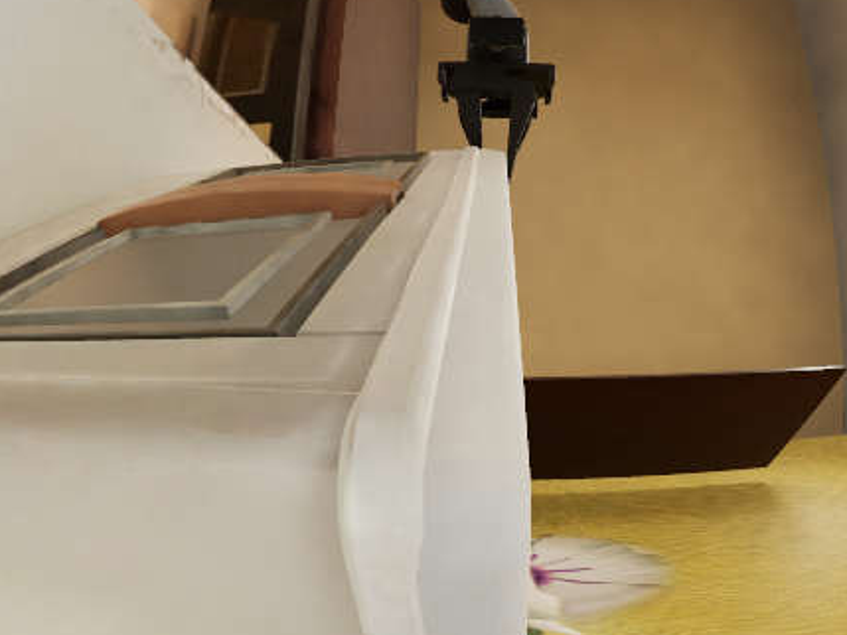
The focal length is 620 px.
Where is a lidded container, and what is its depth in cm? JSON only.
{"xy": [476, 533], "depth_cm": 9.6}
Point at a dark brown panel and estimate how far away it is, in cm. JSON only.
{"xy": [575, 428], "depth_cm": 196.8}
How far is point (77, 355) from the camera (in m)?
0.126
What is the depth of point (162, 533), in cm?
11.1
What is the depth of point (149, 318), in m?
0.167
